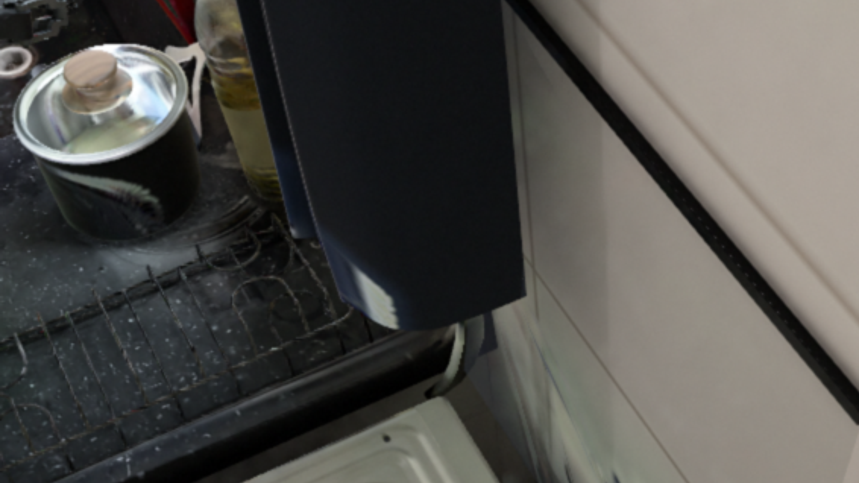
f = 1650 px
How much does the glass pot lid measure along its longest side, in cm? 17 cm
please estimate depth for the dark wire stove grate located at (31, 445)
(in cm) 147 cm
